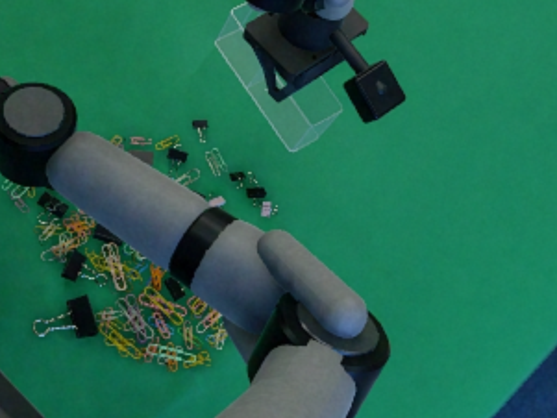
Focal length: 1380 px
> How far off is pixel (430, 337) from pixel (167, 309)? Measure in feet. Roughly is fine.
Around 1 foot.
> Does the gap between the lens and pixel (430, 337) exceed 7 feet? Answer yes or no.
No.
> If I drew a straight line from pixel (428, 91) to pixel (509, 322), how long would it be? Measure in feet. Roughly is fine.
Around 1 foot.
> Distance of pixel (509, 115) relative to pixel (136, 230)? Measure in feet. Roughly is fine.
Around 2 feet.
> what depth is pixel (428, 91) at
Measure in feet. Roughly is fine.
Around 5 feet.
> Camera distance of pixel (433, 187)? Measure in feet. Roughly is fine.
Around 5 feet.
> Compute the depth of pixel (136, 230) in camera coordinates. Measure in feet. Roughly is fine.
Around 3 feet.
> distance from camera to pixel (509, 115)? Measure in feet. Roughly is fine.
Around 5 feet.
